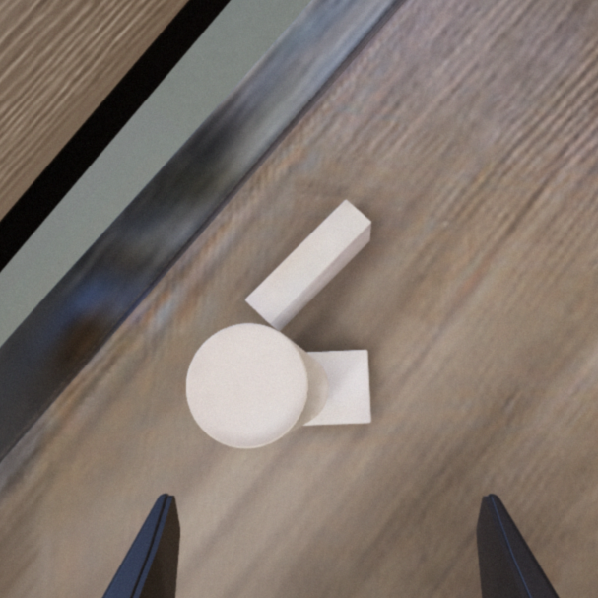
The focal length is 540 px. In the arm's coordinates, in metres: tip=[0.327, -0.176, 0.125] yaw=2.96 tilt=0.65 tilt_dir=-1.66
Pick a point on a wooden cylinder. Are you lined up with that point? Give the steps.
Wooden cylinder: pixel (240, 390)
Going straight down, the gripper lands at: (342, 449)
Error right in the picture ≈ -0.021 m
Error up in the picture ≈ 0.026 m
Picture right, in the arm's axes = (cos(yaw), sin(yaw)) = (cos(2.96), sin(2.96)) = (-0.984, 0.181)
Picture up, in the arm's axes = (-sin(yaw), cos(yaw)) = (-0.181, -0.984)
Move = error right × picture right + error up × picture up = -0.021 × (-0.984, 0.181) + 0.026 × (-0.181, -0.984) = (0.016, -0.029) m
Target = tip + move = (0.327, -0.176) + (0.016, -0.029) = (0.343, -0.205) m
Length of the move = √(0.016² + (-0.029)²) = 0.033 m
Lined up (within 0.02 m)? 0.033 ≥ 0.02, so no
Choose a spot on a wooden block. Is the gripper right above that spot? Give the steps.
Wooden block: pixel (307, 260)
Going straight down, the gripper lands at: (342, 449)
Error right in the picture ≈ -0.014 m
Error up in the picture ≈ 0.080 m
Picture right, in the arm's axes = (cos(yaw), sin(yaw)) = (cos(2.96), sin(2.96)) = (-0.984, 0.181)
Picture up, in the arm's axes = (-sin(yaw), cos(yaw)) = (-0.181, -0.984)
Move = error right × picture right + error up × picture up = -0.014 × (-0.984, 0.181) + 0.080 × (-0.181, -0.984) = (-0.001, -0.081) m
Target = tip + move = (0.327, -0.176) + (-0.001, -0.081) = (0.326, -0.257) m
Length of the move = √((-0.001)² + (-0.081)²) = 0.081 m
Lined up (within 0.02 m)? 0.081 ≥ 0.02, so no
